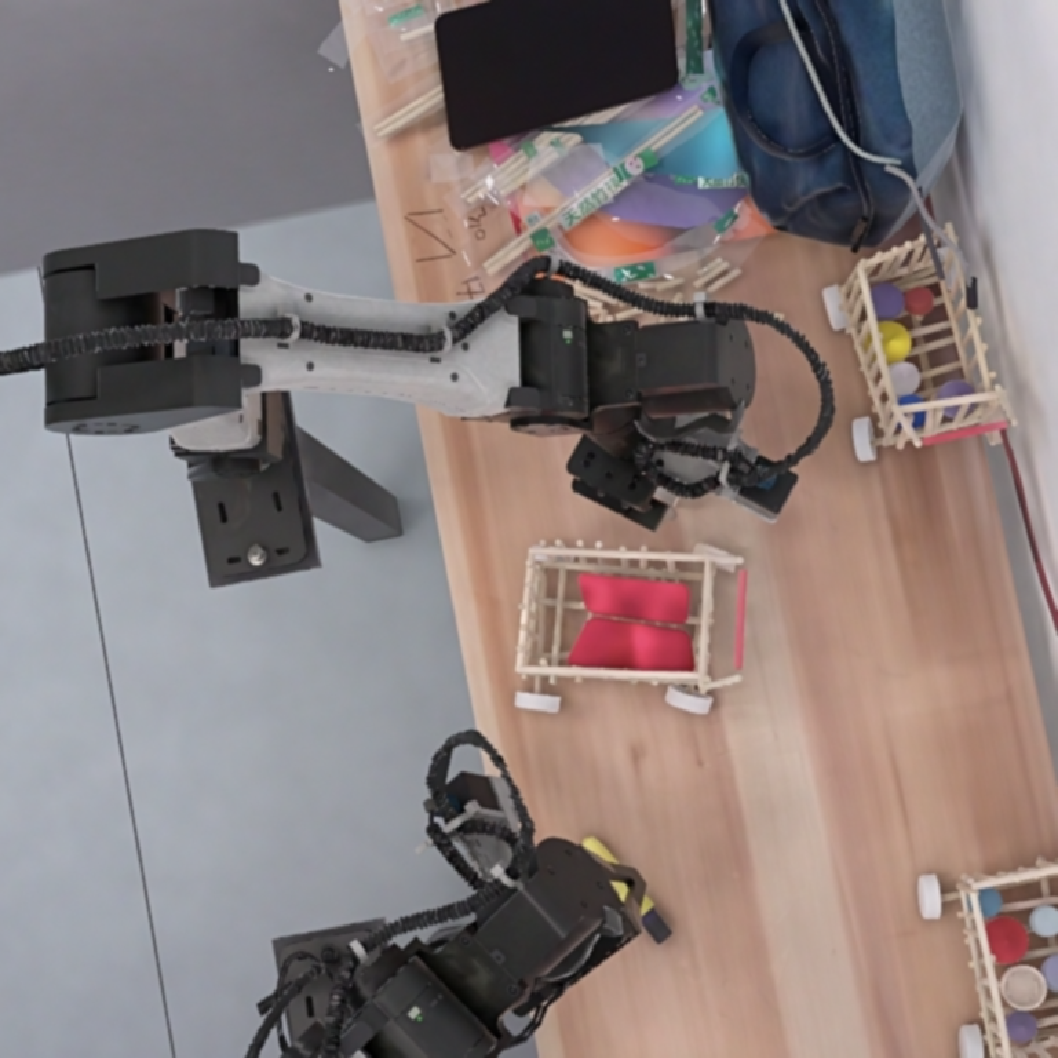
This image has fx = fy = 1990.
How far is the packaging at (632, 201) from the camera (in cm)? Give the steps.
Real size ≈ 17.3 cm
Opposite edges: (527, 153), (749, 255)
Apparent size = √((749 - 527)² + (255 - 153)²) = 244 px
Depth = focal length × real size / apparent size = 1990 × 17.3 / 244 = 141.1 cm
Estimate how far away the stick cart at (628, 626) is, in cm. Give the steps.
Real size ≈ 12.9 cm
Opposite edges: (520, 625), (709, 627)
Apparent size = √((709 - 520)² + (627 - 625)²) = 189 px
Depth = focal length × real size / apparent size = 1990 × 12.9 / 189 = 135.8 cm
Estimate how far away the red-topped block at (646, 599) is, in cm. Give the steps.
Real size ≈ 7.2 cm
Opposite edges: (581, 593), (688, 604)
Apparent size = √((688 - 581)² + (604 - 593)²) = 108 px
Depth = focal length × real size / apparent size = 1990 × 7.2 / 108 = 132.7 cm
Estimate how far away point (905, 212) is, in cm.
134.7
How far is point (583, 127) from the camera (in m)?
1.427
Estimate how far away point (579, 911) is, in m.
1.110
